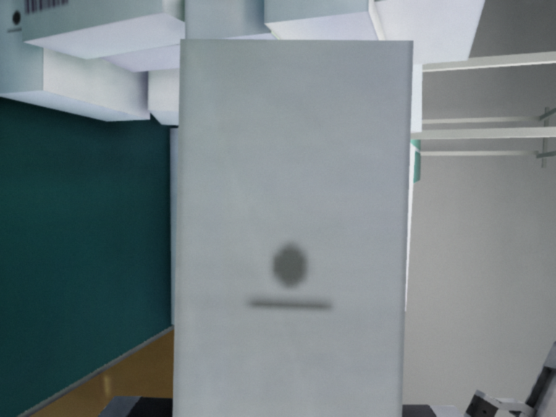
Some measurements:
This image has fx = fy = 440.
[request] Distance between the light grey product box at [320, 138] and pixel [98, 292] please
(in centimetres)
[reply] 26.2 cm
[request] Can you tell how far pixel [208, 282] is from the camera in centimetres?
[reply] 6.5 cm
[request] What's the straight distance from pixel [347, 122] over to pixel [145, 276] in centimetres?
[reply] 29.6 cm
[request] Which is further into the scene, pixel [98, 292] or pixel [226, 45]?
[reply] Pixel [98, 292]
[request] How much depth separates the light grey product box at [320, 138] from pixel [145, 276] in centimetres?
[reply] 26.7 cm
